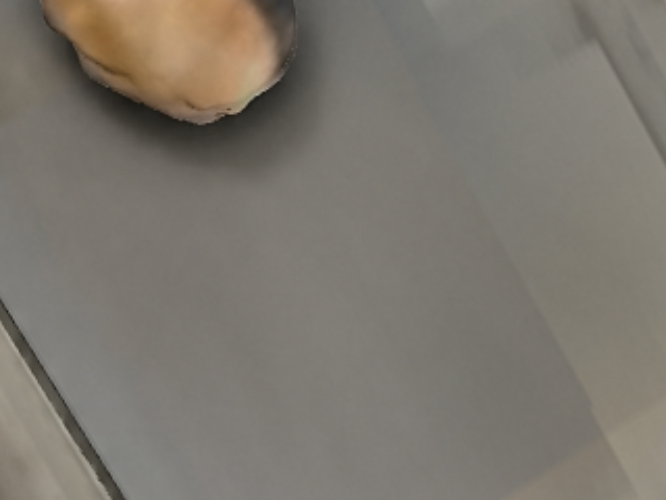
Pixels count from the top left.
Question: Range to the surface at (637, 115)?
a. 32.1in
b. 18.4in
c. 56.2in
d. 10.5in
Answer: d.

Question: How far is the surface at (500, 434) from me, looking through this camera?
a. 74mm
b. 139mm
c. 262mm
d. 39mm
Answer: c.

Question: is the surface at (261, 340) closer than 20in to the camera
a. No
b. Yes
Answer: b.

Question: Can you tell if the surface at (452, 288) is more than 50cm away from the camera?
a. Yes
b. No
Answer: b.

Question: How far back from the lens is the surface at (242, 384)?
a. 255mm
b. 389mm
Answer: a.

